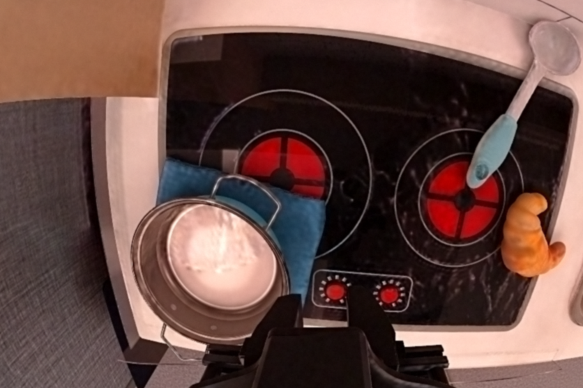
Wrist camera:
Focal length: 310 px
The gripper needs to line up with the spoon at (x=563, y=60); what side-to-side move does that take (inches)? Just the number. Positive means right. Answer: 6.2
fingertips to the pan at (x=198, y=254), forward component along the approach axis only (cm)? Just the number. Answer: 3.9
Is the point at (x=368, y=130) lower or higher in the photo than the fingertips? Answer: higher
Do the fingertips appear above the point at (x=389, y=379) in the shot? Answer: yes
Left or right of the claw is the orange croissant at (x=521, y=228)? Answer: right
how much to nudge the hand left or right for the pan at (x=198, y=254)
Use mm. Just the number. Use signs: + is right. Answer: -84
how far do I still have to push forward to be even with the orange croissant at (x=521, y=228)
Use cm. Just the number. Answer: 3.1
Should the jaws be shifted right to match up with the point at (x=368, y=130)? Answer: yes
